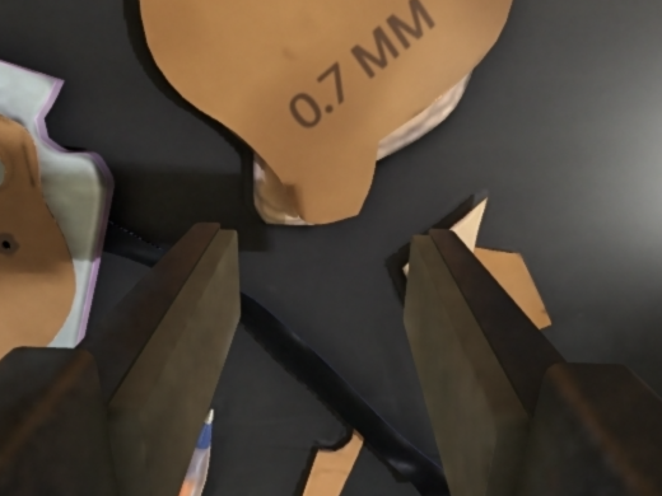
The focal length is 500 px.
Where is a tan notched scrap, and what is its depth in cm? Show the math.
Pixel: (330, 467)
Edges: (313, 462), (347, 477)
Size in the image = sqrt((347 - 313)^2 + (477 - 462)^2) = 37 px
Real size: about 1.1 cm
Depth = focal length * real size / size in the image = 500 * 1.1 / 37 = 14.9 cm
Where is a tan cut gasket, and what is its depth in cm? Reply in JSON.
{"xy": [13, 310], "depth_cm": 11.6}
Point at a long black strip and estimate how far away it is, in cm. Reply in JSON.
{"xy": [420, 466], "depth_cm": 13.4}
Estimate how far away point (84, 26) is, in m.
0.105
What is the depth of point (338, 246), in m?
0.121
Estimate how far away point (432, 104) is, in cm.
10.8
